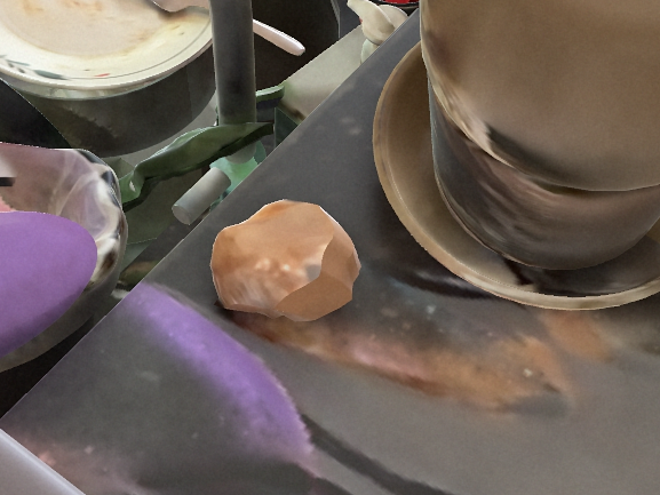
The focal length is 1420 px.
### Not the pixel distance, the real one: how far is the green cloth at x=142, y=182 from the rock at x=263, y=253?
229 millimetres

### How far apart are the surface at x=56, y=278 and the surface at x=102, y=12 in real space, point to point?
427 millimetres

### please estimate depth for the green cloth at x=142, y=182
934 millimetres

